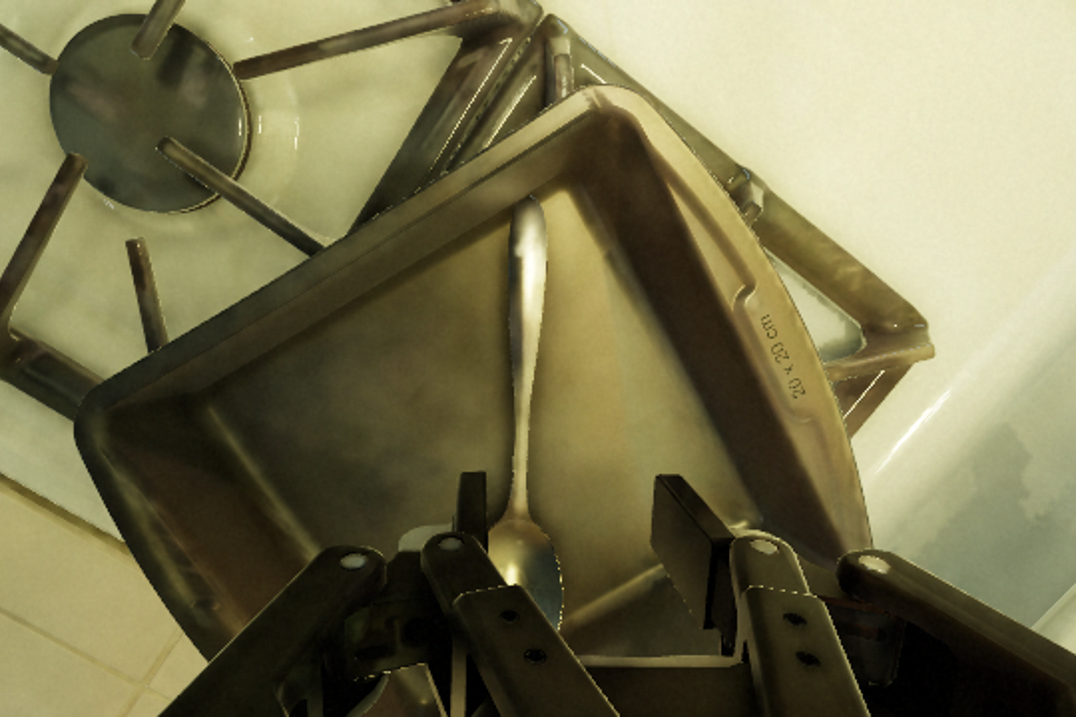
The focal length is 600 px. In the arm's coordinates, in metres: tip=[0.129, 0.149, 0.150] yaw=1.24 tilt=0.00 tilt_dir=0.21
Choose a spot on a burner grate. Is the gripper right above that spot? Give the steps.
Burner grate: pixel (44, 373)
Where the gripper would land: (533, 408)
Error right in the image ≈ -0.215 m
Error up in the image ≈ 0.008 m
Image right, in the arm's axes = (cos(yaw), sin(yaw)) = (cos(1.24), sin(1.24)) = (0.325, 0.946)
Image up, in the arm's axes = (-sin(yaw), cos(yaw)) = (-0.946, 0.325)
Move = error right * image right + error up * image up = -0.215 * (0.325, 0.946) + 0.008 * (-0.946, 0.325) = (-0.077, -0.201) m
New position = tip + move = (0.129, 0.149) + (-0.077, -0.201) = (0.052, -0.052) m
Distance to move = sqrt((-0.077)^2 + (-0.201)^2) = 0.215 m
Lined up (within 0.02 m)? 0.215 >= 0.02, so no
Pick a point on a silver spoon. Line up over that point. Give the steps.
Silver spoon: pixel (525, 554)
Where the gripper would land: (533, 408)
Error right in the image ≈ -0.002 m
Error up in the image ≈ -0.065 m
Image right, in the arm's axes = (cos(yaw), sin(yaw)) = (cos(1.24), sin(1.24)) = (0.325, 0.946)
Image up, in the arm's axes = (-sin(yaw), cos(yaw)) = (-0.946, 0.325)
Move = error right * image right + error up * image up = -0.002 * (0.325, 0.946) + (-0.065) * (-0.946, 0.325) = (0.061, -0.023) m
New position = tip + move = (0.129, 0.149) + (0.061, -0.023) = (0.190, 0.126) m
Distance to move = sqrt(0.061^2 + (-0.023)^2) = 0.065 m
Lined up to begin with (within 0.02 m)? 0.065 >= 0.02, so no
